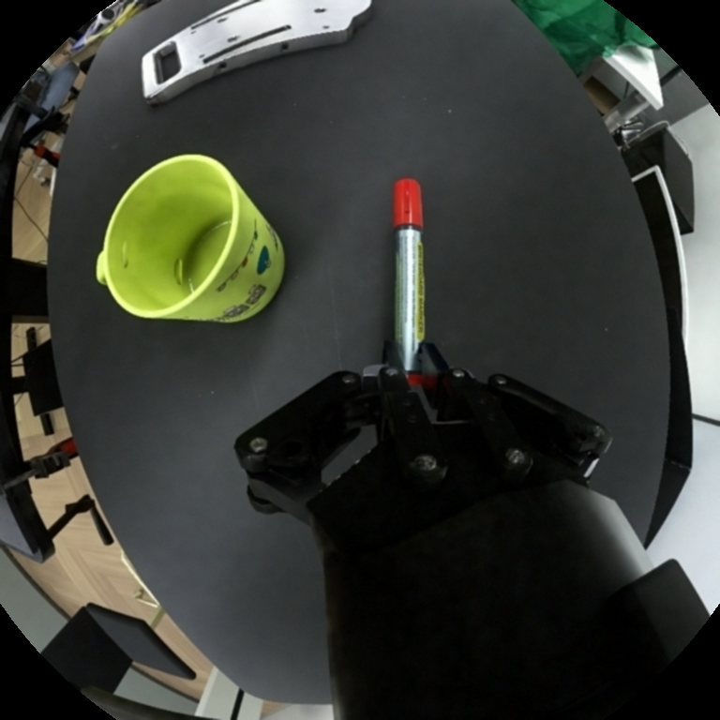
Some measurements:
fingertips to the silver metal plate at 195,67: 14 in
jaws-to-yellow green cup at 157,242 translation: left: 6 in, up: 3 in and forward: 1 in
